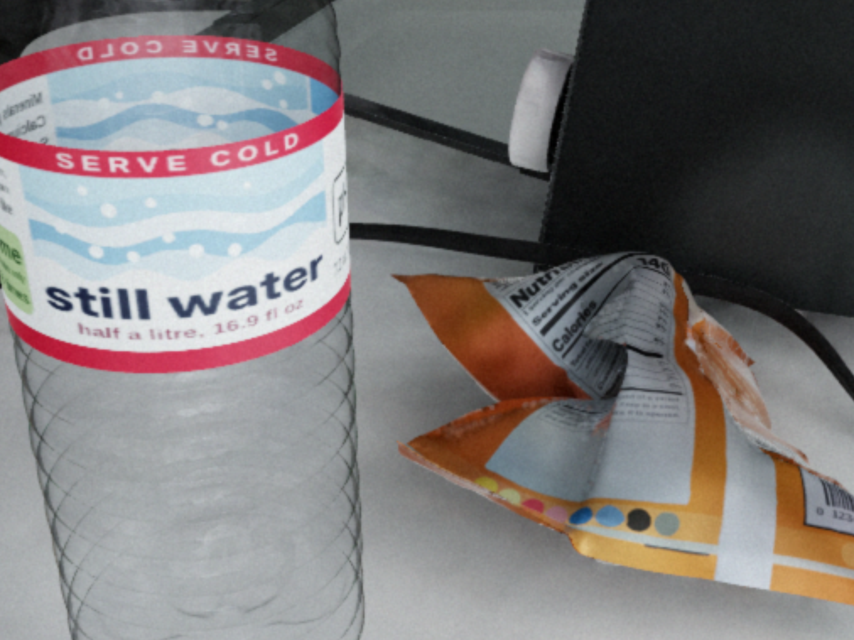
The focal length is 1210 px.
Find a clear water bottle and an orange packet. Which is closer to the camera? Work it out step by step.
Clear water bottle: at (216, 277), depth ≈ 20.0 cm
Orange packet: at (665, 455), depth ≈ 27.8 cm
Depths: 20.0 < 27.8
Answer: clear water bottle
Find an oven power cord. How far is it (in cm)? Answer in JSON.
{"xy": [736, 291], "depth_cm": 38.6}
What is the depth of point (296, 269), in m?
0.21
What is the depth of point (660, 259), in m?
0.34
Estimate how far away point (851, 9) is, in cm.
34.6
